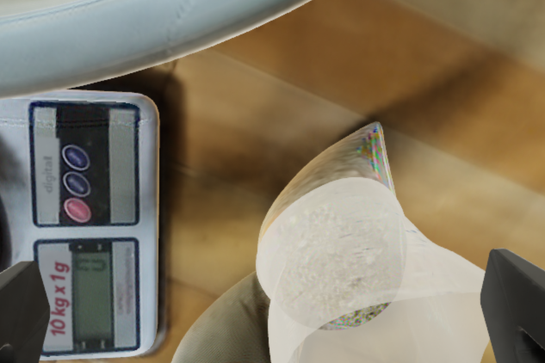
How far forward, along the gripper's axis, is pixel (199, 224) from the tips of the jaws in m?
The axial distance from the jaws to pixel (199, 224) is 0.169 meters.

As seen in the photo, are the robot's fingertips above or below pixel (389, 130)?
The robot's fingertips appear below pixel (389, 130) in the photo.

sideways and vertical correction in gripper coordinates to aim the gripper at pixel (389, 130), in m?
To line the gripper up with pixel (389, 130) in its own frame, it should move 0.068 meters right and 0.069 meters down.

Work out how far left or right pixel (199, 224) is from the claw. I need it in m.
The side-to-side move that centers the gripper on pixel (199, 224) is 0.040 meters left.

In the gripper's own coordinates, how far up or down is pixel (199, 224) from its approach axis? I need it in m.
The gripper's vertical error to pixel (199, 224), expressed in its own frame, is 0.120 meters down.

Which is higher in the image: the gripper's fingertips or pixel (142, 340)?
The gripper's fingertips are higher in the image.

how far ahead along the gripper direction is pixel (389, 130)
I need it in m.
The forward distance from the fingertips along the approach axis to pixel (389, 130) is 0.184 meters.

